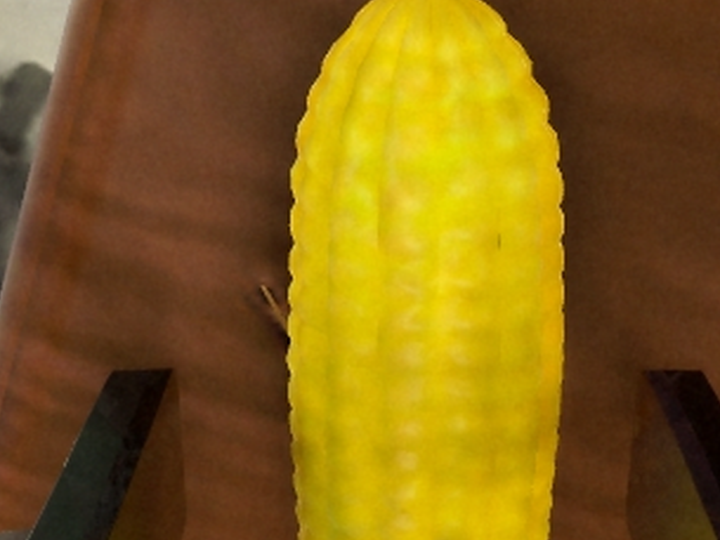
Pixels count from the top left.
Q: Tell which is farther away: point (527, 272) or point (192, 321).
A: It's point (192, 321).
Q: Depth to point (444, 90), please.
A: I'd estimate 98 mm.
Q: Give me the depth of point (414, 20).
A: Somewhere near 99 mm.
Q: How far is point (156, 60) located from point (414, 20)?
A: About 37 mm.
